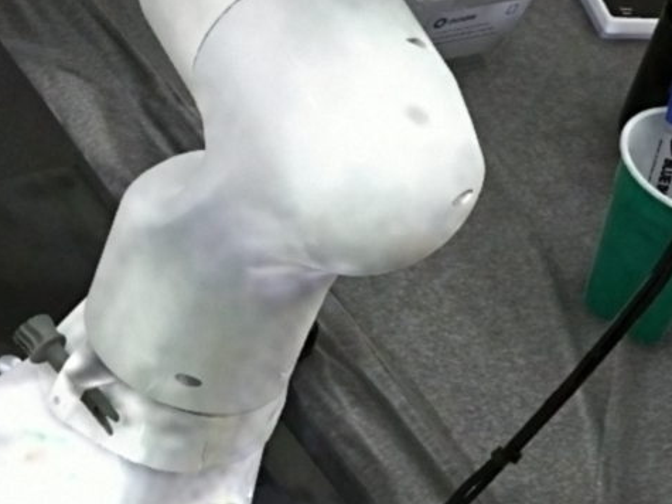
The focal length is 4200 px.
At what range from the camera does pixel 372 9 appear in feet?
6.365

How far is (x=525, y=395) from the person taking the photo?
2468 millimetres

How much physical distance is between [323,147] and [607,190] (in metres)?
0.757

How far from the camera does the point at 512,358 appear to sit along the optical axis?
249.0 cm

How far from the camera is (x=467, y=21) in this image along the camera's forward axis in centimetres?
263.3

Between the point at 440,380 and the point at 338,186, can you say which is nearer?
the point at 338,186

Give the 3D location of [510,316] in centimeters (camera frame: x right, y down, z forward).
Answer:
(10.4, 3.9, 251.7)

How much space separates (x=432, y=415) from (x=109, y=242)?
408mm

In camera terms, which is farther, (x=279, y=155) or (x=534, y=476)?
(x=534, y=476)

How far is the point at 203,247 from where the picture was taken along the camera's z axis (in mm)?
1994

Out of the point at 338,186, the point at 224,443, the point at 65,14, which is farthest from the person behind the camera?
the point at 65,14

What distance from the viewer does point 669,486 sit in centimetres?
244.6

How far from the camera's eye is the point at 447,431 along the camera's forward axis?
95.46 inches

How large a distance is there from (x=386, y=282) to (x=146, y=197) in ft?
1.587

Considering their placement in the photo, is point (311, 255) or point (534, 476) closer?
point (311, 255)

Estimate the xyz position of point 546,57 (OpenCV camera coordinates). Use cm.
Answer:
(13.6, -12.6, 271.9)

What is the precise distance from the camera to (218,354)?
2.047m

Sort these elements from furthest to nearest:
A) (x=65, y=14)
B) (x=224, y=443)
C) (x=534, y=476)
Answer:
(x=65, y=14)
(x=534, y=476)
(x=224, y=443)

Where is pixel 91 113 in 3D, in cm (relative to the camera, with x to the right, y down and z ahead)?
(-14.7, -8.3, 251.6)

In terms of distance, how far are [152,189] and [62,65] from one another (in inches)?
20.09

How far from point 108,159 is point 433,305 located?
21.2 cm

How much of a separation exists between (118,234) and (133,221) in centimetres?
2.0

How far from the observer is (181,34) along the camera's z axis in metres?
1.976
